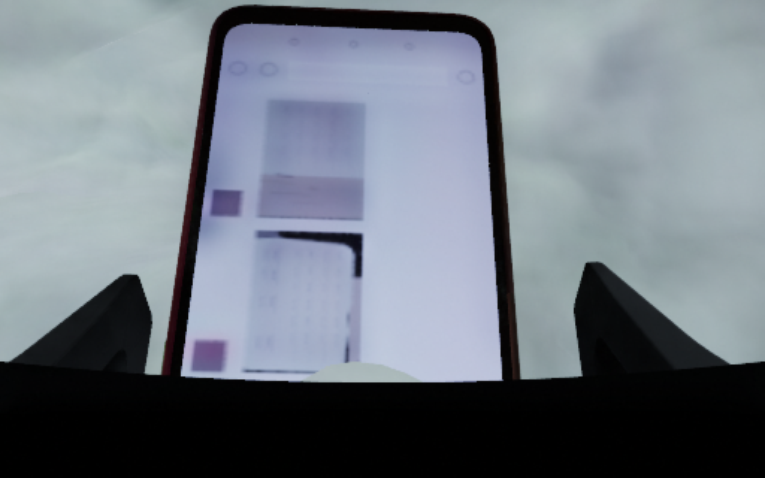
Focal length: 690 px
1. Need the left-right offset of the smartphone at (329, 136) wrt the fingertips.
0.9 cm left.
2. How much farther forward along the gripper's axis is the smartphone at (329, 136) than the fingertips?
Approx. 5.0 cm.
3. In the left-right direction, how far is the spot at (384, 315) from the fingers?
0.5 cm right.
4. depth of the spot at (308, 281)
Approx. 15.8 cm.
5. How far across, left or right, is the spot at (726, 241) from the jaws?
9.5 cm right.
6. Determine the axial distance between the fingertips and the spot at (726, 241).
Approx. 3.7 cm.
